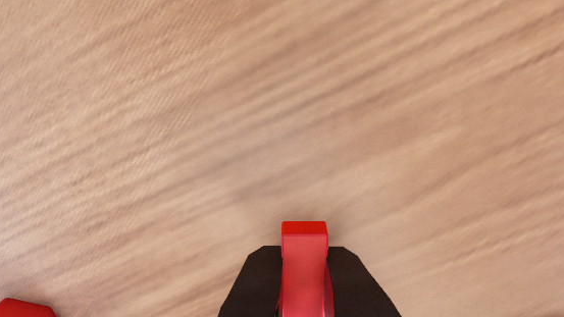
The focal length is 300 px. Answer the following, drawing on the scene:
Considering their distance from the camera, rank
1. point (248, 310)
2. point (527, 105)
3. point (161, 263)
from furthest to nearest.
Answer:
point (161, 263) → point (527, 105) → point (248, 310)

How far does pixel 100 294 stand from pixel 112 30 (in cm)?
12.4

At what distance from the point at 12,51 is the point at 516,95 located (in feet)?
0.598

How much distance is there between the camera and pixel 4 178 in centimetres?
12.6

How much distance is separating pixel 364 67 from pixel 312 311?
9.5 centimetres

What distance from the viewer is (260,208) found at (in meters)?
0.129

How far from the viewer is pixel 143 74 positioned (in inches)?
4.25

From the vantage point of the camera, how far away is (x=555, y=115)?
0.361ft

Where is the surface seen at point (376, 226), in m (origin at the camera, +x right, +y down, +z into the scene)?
(0.042, 0.030, 0.131)

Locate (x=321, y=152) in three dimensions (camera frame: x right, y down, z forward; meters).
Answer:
(0.016, -0.003, 0.118)

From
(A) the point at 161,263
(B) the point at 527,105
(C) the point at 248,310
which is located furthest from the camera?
(A) the point at 161,263

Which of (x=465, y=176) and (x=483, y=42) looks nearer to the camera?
(x=483, y=42)

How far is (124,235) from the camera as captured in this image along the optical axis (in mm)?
136

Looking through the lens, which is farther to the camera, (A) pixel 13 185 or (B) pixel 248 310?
(A) pixel 13 185

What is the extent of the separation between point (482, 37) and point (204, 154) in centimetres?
11.0

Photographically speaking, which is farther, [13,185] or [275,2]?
[13,185]

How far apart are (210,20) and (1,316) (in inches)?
6.45

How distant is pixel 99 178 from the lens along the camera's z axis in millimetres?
125

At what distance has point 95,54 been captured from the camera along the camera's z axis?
0.106 meters

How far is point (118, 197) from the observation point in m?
0.128

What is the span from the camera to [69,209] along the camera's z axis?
0.430ft

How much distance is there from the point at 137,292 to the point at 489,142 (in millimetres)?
171

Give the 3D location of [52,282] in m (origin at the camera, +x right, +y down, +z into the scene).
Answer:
(-0.110, 0.059, 0.147)
